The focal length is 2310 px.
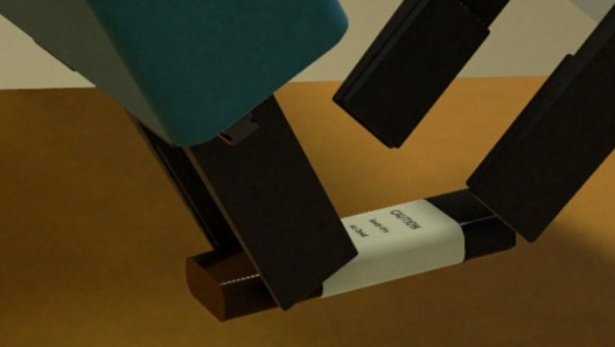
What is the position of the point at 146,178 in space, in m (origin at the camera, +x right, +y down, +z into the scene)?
(-0.060, 0.002, 0.858)

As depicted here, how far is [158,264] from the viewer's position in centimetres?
80.8

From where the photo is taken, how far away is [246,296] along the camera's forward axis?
567 millimetres

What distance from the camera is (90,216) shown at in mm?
817

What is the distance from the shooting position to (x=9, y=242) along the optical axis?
0.780 m

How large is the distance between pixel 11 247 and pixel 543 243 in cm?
26.1

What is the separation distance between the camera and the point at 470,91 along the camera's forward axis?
1053mm

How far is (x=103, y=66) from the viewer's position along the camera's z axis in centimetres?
49.0

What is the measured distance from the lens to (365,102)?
2.017ft

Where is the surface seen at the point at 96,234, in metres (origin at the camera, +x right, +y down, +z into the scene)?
(-0.074, 0.021, 0.808)

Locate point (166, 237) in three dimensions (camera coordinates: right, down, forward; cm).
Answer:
(-5.1, 2.3, 82.6)

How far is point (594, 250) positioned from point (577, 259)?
17 millimetres

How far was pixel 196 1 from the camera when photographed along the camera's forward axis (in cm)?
46.4

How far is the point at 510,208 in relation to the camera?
561mm
